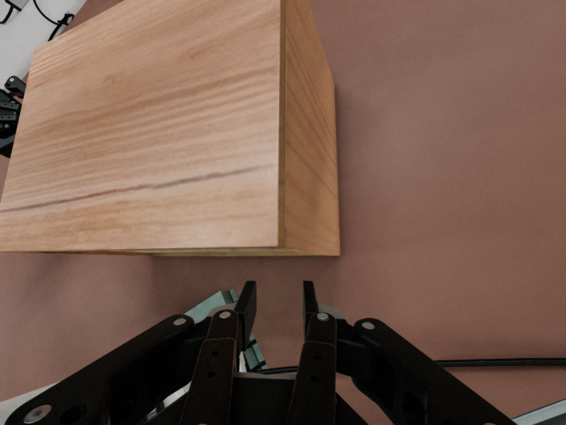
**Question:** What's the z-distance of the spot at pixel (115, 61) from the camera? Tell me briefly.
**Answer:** Looks like 0.253 meters.

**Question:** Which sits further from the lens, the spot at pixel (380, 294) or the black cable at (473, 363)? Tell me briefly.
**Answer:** Probably the spot at pixel (380, 294).

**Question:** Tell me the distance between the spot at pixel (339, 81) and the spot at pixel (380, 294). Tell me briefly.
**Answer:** Estimated: 0.307 meters.

